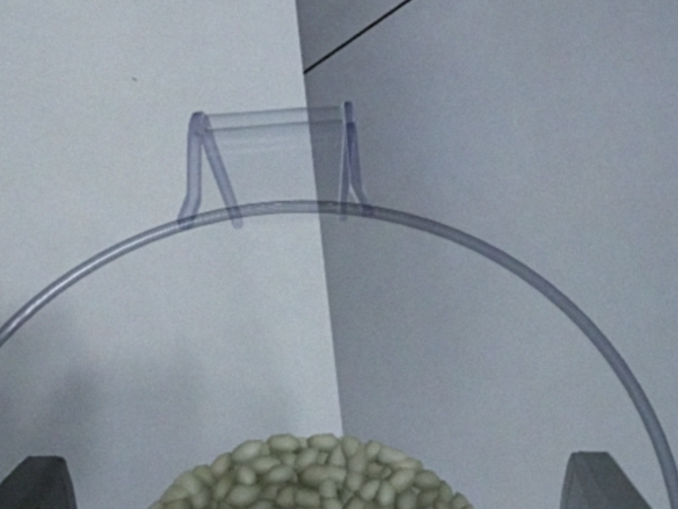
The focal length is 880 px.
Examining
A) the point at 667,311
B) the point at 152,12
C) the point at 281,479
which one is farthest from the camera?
the point at 152,12

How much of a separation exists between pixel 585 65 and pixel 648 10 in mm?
37

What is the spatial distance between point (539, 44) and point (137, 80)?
0.663 feet

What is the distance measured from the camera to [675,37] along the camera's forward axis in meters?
0.40

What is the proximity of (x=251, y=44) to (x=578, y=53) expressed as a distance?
169mm

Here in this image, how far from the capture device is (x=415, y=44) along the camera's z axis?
515 millimetres

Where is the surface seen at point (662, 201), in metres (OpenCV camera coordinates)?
(0.140, -0.023, 0.381)

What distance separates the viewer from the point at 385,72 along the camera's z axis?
0.52m

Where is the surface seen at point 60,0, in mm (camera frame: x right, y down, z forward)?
(-116, -106, 376)

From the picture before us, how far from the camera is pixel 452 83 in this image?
48.6 centimetres

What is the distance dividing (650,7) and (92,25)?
0.25 meters

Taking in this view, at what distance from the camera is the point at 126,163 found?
1.204 feet

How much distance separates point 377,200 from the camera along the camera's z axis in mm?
497

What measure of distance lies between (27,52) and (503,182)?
227mm

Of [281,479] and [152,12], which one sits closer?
[281,479]

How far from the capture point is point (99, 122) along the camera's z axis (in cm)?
36.4

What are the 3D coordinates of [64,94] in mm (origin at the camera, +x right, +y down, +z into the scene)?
(-109, -63, 356)

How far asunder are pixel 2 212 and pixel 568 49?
0.28 meters

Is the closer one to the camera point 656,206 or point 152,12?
point 656,206

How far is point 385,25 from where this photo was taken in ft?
1.76

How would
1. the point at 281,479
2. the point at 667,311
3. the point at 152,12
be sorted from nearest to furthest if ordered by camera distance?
1. the point at 281,479
2. the point at 667,311
3. the point at 152,12

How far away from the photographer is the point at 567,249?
40.5 centimetres
